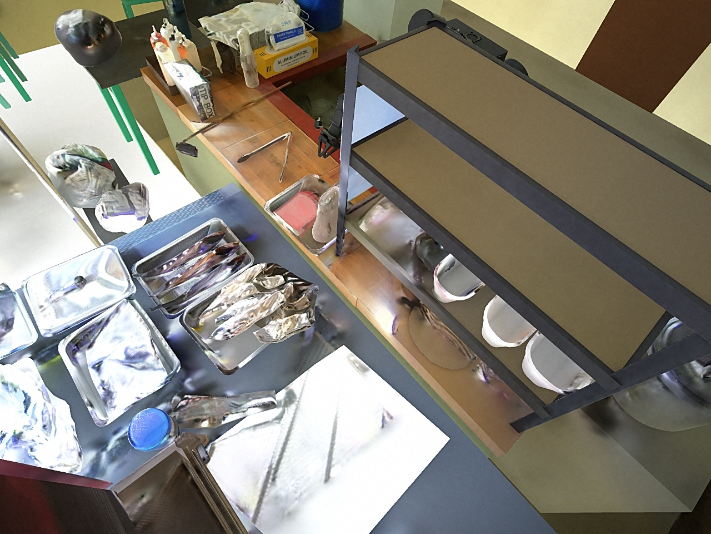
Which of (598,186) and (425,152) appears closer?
(598,186)

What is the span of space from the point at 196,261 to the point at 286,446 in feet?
2.572

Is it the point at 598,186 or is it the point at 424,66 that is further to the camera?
the point at 424,66

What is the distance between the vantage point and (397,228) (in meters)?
1.344

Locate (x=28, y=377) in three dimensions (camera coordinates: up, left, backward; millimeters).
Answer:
(-356, 1054, -1246)

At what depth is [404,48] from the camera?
925 mm

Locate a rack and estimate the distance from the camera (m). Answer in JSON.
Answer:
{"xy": [535, 222], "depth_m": 1.020}

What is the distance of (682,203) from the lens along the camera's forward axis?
71.3cm

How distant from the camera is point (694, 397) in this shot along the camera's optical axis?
100.0 cm

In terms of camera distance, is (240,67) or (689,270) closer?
(689,270)

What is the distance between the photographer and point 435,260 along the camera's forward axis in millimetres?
1210

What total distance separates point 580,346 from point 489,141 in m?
0.479

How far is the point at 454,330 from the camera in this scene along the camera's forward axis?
1.180 metres

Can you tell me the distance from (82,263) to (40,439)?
0.637 metres

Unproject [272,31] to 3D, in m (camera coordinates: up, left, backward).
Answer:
(1.217, 0.431, -2.002)

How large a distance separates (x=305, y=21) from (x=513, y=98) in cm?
189.9

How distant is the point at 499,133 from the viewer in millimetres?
781

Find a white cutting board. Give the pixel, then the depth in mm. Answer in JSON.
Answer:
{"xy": [355, 458], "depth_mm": 1227}

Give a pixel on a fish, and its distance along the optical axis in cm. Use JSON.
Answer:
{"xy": [198, 269], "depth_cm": 152.5}

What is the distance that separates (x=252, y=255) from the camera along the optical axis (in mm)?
1560

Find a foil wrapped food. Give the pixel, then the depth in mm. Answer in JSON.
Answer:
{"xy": [298, 325], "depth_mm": 1344}
